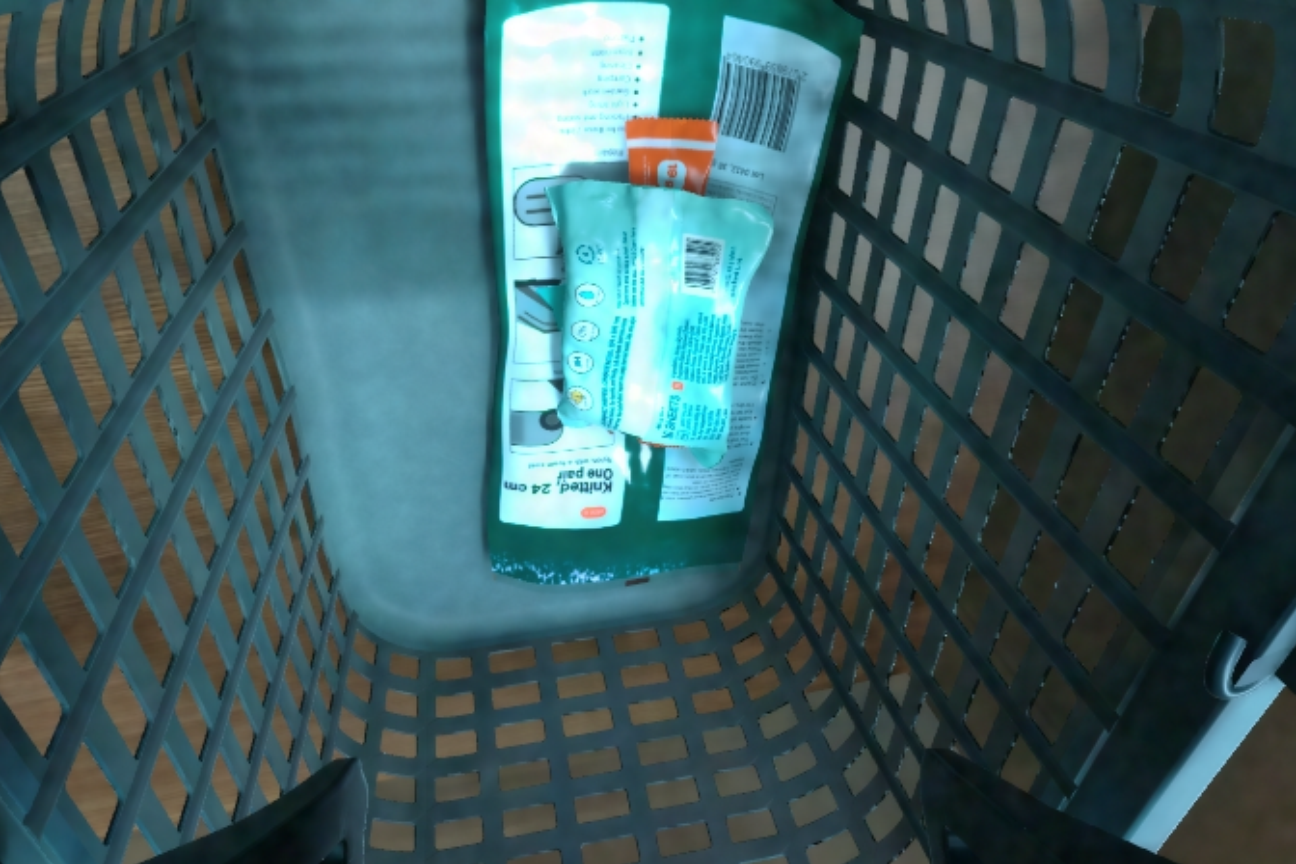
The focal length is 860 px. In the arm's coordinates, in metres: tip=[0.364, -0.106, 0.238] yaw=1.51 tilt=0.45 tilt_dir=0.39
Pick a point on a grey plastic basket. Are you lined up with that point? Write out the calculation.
Grey plastic basket: pixel (377, 417)
Going straight down, the gripper lands at: (523, 247)
Offset right in the image ≈ -0.073 m
Offset up in the image ≈ -0.085 m
Image right, in the arm's axes = (cos(yaw), sin(yaw)) = (cos(1.51), sin(1.51)) = (0.061, 0.998)
Image up, in the arm's axes = (-sin(yaw), cos(yaw)) = (-0.998, 0.061)
Move = offset right · image right + offset up · image up = -0.073 · (0.061, 0.998) + (-0.085) · (-0.998, 0.061) = (0.080, -0.078) m
Goal = tip + move = (0.364, -0.106) + (0.080, -0.078) = (0.444, -0.184) m
Length of the move = √(0.080² + (-0.078)²) = 0.112 m
Lined up (within 0.02 m)? 0.112 ≥ 0.02, so no
